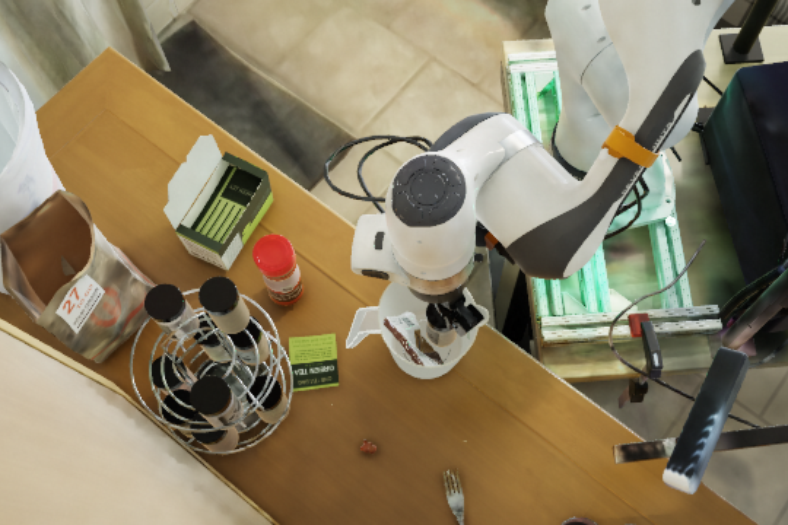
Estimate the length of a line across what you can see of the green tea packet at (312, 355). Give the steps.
Real size ≈ 7.2 cm
Endpoints: (311, 337), (315, 387)
Size in pixels = √((315 − 311)² + (387 − 337)²) = 50 px
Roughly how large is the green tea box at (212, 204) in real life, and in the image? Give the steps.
Real size ≈ 14.7 cm
Endpoints: (185, 246), (242, 159)
Size in pixels = √((242 − 185)² + (246 − 159)²) = 104 px
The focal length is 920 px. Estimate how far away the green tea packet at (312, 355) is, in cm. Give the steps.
Distance = focal length × real size ÷ size in pixels = 920 × 7.2 ÷ 50 = 132.5 cm
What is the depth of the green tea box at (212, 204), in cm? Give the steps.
Distance = focal length × real size ÷ size in pixels = 920 × 14.7 ÷ 104 = 130.0 cm
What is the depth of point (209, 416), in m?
1.02
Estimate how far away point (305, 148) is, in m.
2.40
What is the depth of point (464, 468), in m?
1.23
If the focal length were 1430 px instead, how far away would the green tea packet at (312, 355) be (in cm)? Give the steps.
Distance = focal length × real size ÷ size in pixels = 1430 × 7.2 ÷ 50 = 205.9 cm
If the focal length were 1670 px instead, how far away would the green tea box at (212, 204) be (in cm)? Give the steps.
Distance = focal length × real size ÷ size in pixels = 1670 × 14.7 ÷ 104 = 236.0 cm
